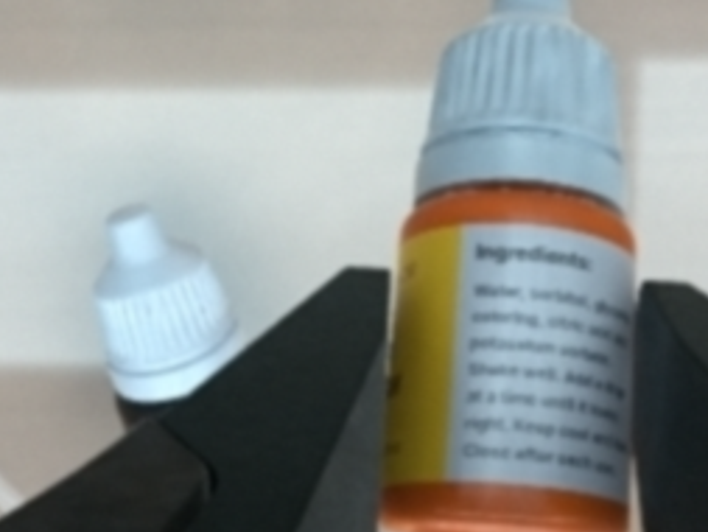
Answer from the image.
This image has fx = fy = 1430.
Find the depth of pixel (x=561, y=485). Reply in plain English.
Looks like 9.9 centimeters.
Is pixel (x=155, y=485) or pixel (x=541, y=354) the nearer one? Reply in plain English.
I'd say pixel (x=155, y=485).
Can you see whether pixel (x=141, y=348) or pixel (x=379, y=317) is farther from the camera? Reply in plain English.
My answer is pixel (x=141, y=348).
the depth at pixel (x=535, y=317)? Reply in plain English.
10.2 centimeters or so.
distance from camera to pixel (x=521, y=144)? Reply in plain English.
Depth: 10.7 centimeters.
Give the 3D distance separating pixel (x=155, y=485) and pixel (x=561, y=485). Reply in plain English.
Straight line: 3.9 centimeters.
